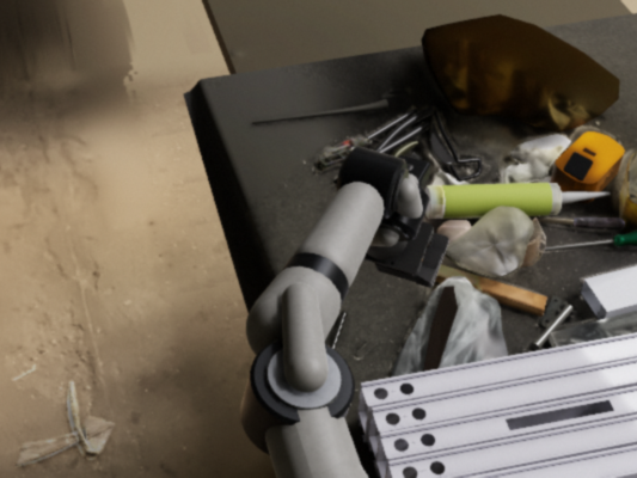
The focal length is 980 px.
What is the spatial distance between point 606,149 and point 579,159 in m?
0.06

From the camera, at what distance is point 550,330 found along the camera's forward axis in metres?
1.35

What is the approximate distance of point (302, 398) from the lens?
78.8 cm

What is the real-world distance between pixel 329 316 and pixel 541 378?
0.45 m

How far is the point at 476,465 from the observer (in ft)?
3.70

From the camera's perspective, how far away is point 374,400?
1.19 m

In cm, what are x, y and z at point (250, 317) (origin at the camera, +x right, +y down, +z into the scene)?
(-6.0, 6.9, 86.0)

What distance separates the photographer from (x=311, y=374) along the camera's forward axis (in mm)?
781

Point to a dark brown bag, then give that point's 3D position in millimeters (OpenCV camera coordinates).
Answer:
(571, 95), at (419, -238, 1610)

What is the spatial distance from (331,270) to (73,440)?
1.68 m

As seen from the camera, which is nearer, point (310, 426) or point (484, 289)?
point (310, 426)

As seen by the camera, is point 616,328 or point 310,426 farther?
point 616,328

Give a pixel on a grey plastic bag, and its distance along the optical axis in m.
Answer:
(495, 258), 1.384 m

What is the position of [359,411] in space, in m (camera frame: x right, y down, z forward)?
(0.052, 0.219, 1.243)

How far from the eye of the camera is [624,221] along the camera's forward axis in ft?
4.91

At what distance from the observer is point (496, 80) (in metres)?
1.63

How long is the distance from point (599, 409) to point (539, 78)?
0.64 metres

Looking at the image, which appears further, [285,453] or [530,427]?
[530,427]

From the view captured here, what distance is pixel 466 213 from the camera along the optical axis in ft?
4.86
